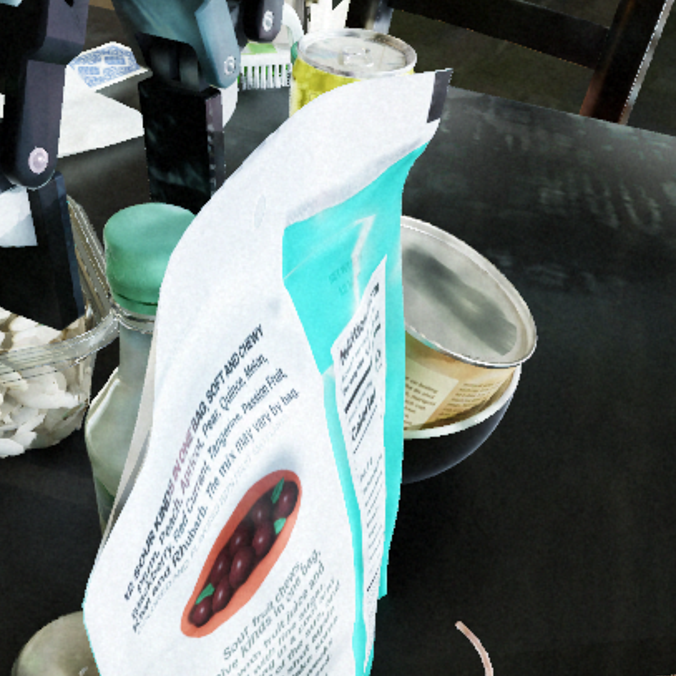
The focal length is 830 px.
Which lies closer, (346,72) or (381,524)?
(381,524)

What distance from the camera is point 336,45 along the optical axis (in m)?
0.389

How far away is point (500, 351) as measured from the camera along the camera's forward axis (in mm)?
316

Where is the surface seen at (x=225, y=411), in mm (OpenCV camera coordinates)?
(-24, 16, 176)

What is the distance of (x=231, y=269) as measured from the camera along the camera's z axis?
165 mm

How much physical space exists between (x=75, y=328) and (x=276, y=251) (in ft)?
0.643

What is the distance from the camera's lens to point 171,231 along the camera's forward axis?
0.210 metres

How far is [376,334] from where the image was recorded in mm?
241

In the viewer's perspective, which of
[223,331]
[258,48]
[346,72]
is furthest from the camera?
[258,48]

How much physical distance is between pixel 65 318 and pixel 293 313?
5.2 centimetres

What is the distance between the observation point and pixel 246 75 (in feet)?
2.235

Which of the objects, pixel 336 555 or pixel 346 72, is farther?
pixel 346 72

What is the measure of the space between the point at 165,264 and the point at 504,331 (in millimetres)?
165

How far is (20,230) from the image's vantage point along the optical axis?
17.3 centimetres

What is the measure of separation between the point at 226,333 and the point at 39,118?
56 mm

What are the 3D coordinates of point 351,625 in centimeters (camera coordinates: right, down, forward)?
(0.4, 8.4, 23.8)

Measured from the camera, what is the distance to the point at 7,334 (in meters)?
0.350

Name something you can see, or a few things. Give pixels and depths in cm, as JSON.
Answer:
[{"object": "white green pouch", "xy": [304, 374], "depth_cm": 19.7}]
